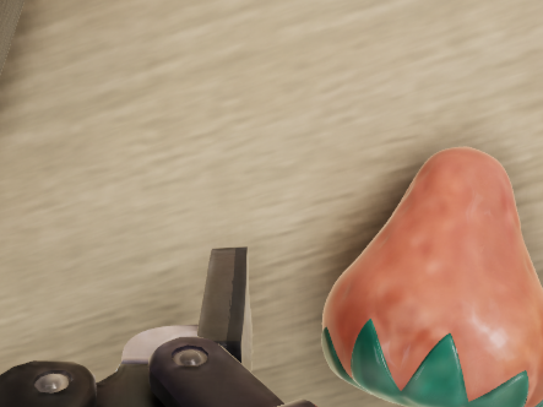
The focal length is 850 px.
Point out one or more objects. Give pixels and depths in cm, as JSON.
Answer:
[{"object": "red strawberry toy", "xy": [472, 309], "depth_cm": 14.2}]

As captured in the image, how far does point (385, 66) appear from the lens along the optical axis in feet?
0.545

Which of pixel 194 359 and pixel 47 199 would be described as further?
pixel 47 199

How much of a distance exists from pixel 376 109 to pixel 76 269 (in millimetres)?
73

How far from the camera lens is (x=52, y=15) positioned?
0.163 metres

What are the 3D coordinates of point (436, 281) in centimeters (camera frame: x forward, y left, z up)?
(14.6, -2.9, -1.3)

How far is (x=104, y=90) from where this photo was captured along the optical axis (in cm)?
16.9

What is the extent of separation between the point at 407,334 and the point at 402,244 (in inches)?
0.70

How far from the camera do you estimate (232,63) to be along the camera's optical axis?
0.166 meters

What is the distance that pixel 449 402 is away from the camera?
5.59 inches

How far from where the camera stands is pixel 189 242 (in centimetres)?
18.1

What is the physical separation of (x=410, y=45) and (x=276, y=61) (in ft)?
0.086

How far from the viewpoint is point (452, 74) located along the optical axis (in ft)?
0.546

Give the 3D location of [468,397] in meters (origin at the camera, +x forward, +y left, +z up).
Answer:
(0.142, -0.033, -0.033)

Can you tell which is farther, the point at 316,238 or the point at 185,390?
the point at 316,238

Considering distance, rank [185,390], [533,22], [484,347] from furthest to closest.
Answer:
[533,22]
[484,347]
[185,390]

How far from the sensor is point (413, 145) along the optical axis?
0.172 metres

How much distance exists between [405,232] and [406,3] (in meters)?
0.044
